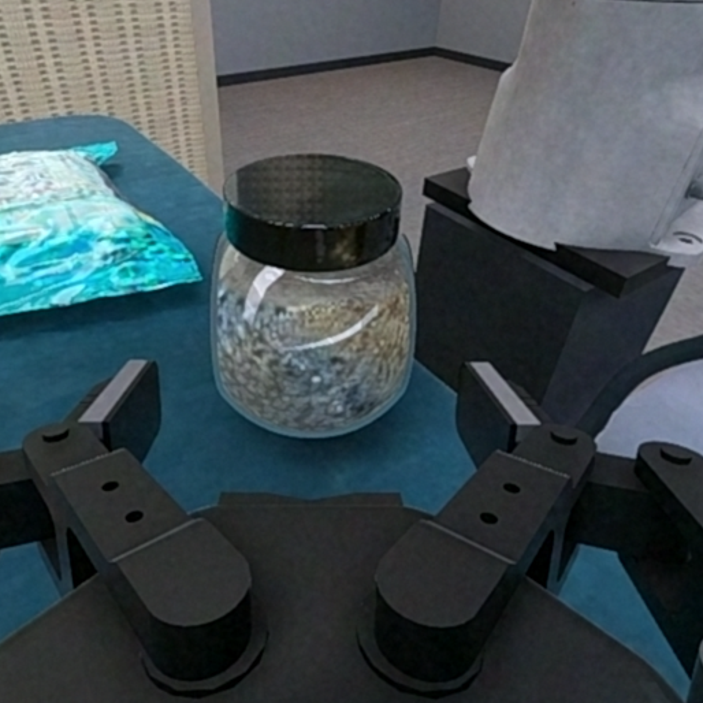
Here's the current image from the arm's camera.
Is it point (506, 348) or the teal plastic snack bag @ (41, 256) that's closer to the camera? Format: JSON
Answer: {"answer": "teal plastic snack bag @ (41, 256)"}
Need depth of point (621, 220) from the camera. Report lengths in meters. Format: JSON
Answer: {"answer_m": 0.328}
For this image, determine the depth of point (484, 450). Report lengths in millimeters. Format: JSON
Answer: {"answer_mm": 134}
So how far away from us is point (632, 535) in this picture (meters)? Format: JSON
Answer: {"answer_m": 0.108}
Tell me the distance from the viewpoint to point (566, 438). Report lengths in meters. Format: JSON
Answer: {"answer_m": 0.108}
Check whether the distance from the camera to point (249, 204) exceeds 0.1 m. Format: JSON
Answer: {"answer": true}
